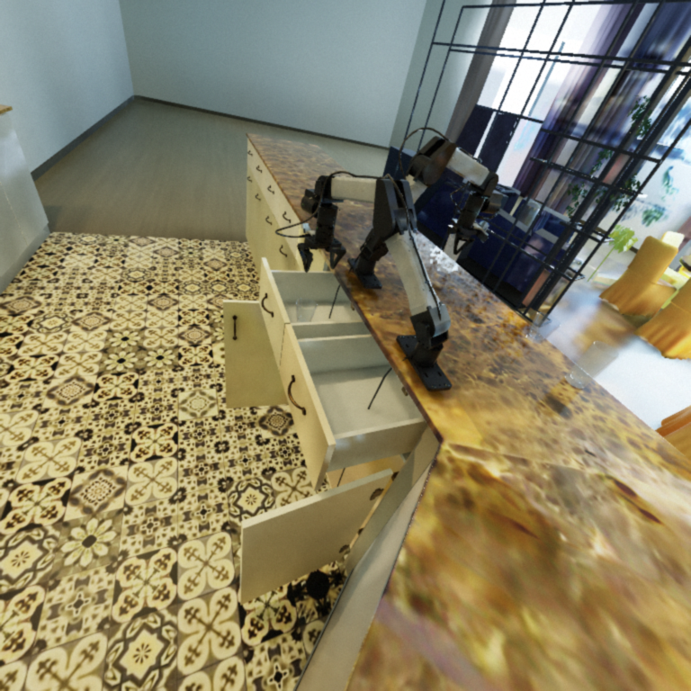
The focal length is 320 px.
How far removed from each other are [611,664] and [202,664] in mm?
1190

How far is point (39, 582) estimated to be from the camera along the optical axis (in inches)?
43.89

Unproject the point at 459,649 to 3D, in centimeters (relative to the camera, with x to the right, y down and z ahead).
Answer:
(15.2, 40.7, 43.1)

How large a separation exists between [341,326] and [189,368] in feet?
4.34

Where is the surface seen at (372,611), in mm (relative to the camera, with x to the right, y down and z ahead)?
(44, 438, 530)

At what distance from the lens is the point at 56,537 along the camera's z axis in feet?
3.99

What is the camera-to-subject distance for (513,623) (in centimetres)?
46.7

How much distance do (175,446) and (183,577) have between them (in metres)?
0.57

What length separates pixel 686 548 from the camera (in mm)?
621

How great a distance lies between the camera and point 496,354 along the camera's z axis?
98.7cm

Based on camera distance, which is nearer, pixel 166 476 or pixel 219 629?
pixel 219 629

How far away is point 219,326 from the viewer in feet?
7.59

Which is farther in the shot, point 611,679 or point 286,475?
point 286,475

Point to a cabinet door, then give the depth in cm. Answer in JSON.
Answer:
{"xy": [267, 568], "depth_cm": 95.8}

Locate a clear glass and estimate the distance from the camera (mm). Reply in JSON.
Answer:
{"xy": [541, 323], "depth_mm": 1038}

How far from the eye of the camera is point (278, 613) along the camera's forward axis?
118.9 centimetres

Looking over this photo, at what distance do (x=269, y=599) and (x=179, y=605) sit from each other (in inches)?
12.37

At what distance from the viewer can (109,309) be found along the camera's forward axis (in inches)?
86.60

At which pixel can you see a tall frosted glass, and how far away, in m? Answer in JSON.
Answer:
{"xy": [605, 356], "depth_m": 0.861}

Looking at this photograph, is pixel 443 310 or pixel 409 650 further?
pixel 443 310
